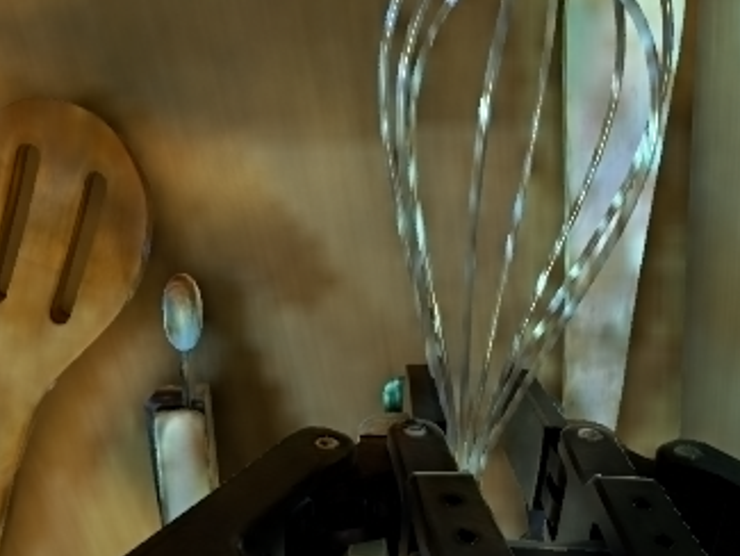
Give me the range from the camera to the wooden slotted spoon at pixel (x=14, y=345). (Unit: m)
0.185 m.

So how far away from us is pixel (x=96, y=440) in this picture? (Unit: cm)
21.0 cm.

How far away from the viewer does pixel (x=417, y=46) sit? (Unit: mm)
192 mm.

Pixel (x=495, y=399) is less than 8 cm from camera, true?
No.

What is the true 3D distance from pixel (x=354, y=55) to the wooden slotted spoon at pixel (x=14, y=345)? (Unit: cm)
13.5 cm.

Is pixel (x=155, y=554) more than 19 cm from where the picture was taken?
No.

